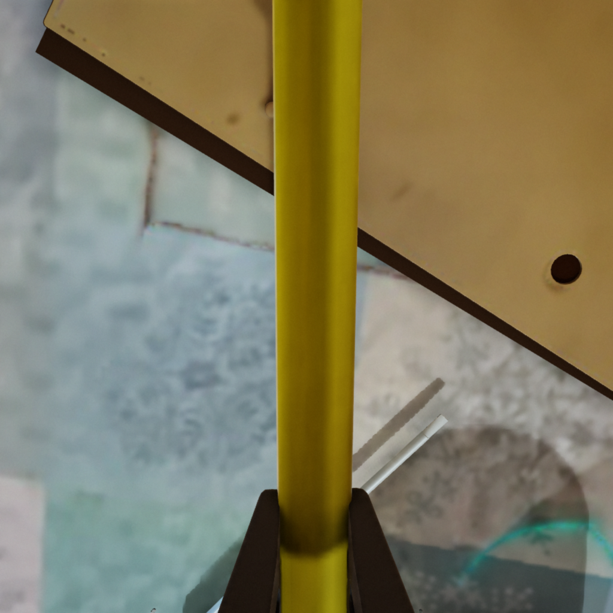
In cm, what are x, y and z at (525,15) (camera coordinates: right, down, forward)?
(5.3, -7.1, 16.0)

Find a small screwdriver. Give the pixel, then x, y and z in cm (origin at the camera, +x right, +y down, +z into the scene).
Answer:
[412, 448], at (3.3, 4.4, 20.5)

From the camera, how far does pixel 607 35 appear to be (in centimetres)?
16.0

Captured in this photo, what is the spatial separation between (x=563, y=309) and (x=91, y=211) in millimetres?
138

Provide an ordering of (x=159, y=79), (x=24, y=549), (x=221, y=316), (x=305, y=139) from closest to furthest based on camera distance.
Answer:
(x=305, y=139)
(x=159, y=79)
(x=221, y=316)
(x=24, y=549)

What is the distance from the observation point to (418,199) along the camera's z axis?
0.562 ft

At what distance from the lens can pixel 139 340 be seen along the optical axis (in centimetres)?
20.7

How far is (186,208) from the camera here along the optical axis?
19.6 centimetres

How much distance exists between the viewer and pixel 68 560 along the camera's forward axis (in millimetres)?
229

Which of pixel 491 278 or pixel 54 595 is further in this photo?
pixel 54 595

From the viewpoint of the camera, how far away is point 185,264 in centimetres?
20.0

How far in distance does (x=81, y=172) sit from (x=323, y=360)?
123 mm

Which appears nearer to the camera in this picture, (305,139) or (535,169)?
(305,139)

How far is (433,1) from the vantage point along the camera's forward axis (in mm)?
159

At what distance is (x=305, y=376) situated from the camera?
10.4 centimetres

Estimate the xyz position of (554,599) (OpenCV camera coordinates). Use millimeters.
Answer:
(86, 102, 228)

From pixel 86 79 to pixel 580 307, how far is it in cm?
14.3

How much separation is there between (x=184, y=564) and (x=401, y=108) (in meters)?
0.167
